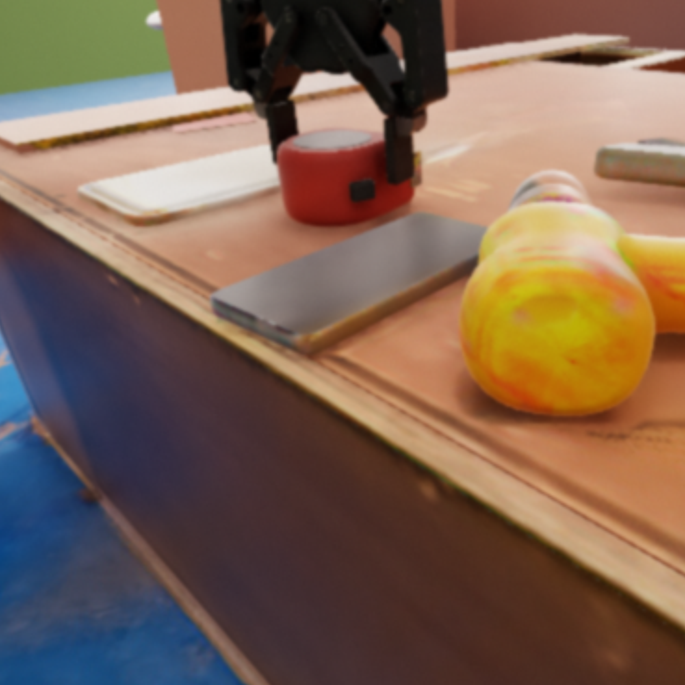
Q: Which is the far one, the yellow cordless drill at (531, 305) or point (309, 0)?
A: point (309, 0)
Q: Tell me the distance from the camera to the red tape measure at (344, 164). Round it.
A: 42 centimetres
Q: Is point (671, 407) or the dark grey phone at (351, 292) the nearer one?
A: point (671, 407)
Q: how far apart the dark grey phone at (351, 292) and the yellow cordless drill at (531, 305)
Round it.
A: 12 centimetres
Q: Which is closer: point (459, 390), point (559, 39)?
A: point (459, 390)
Q: Range to point (231, 361)? Round it.
A: 33 centimetres
Q: Can you tell how far point (637, 292) is from the camera? Round it.
A: 21 centimetres
